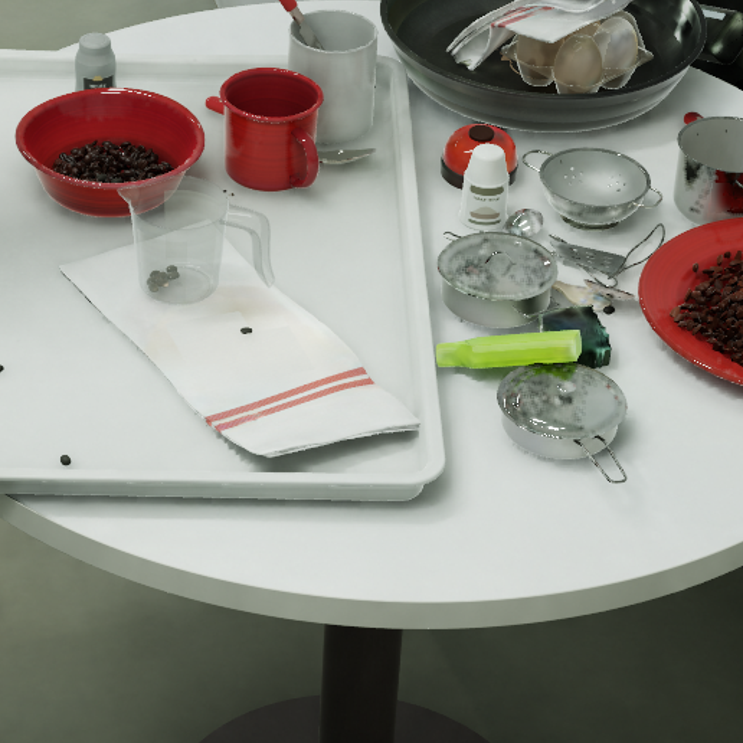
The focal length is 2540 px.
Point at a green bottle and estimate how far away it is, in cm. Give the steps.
Location: (498, 350)
Opposite edges: (436, 355), (581, 345)
Size in the image = √((581 - 436)² + (355 - 345)²) = 145 px
Actual size ≈ 11.7 cm
Depth = focal length × actual size / size in the image = 2540 × 11.7 / 145 = 205.0 cm
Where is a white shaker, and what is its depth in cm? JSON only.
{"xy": [483, 182], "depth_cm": 218.5}
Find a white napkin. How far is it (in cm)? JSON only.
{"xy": [236, 385], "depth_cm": 200.3}
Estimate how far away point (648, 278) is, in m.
2.118
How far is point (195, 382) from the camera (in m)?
2.005
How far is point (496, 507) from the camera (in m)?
1.907
